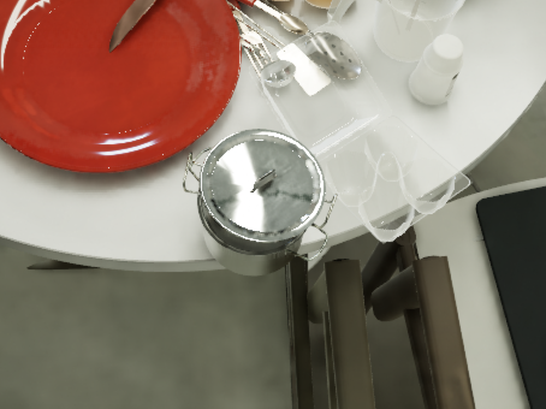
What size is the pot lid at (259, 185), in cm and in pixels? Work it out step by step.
Actual span ≈ 10.1 cm
Edges: (199, 185), (325, 185)
Span in pixels = 325 - 199 = 126 px
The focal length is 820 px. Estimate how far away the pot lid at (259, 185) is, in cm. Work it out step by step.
Distance from the camera = focal length * actual span / span in pixels = 820 * 10.1 / 126 = 65.7 cm
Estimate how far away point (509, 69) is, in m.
0.836
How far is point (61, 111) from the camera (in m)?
0.772
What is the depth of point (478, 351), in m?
1.053
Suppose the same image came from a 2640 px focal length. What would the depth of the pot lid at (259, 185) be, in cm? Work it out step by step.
Distance from the camera = focal length * actual span / span in pixels = 2640 * 10.1 / 126 = 211.6 cm
